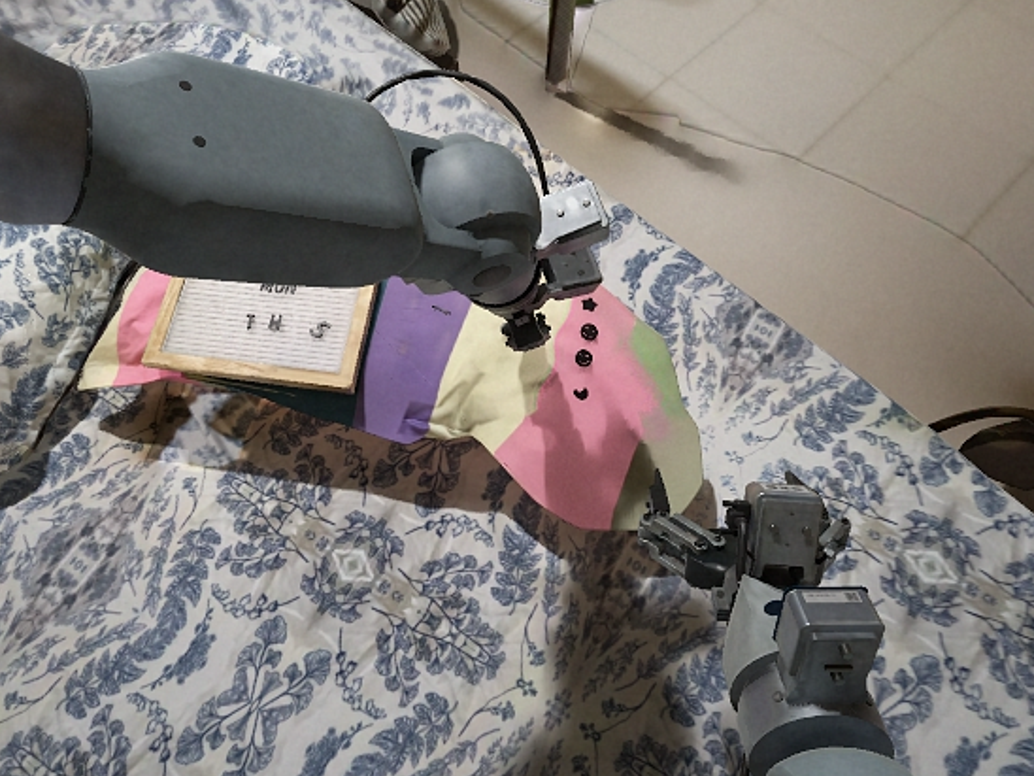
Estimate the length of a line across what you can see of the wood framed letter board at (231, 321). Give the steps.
True size ≈ 23.1 cm
Opposite edges: (158, 312), (365, 339)
Apparent size = √((365 − 158)² + (339 − 312)²) = 209 px
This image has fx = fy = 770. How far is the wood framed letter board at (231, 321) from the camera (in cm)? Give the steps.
Depth = focal length × true size ÷ apparent size = 770 × 23.1 ÷ 209 = 85.1 cm
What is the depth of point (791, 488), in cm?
48.9
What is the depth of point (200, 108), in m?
0.359
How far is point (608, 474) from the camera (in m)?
0.792
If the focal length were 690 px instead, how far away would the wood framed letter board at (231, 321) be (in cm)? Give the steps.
Depth = focal length × true size ÷ apparent size = 690 × 23.1 ÷ 209 = 76.3 cm
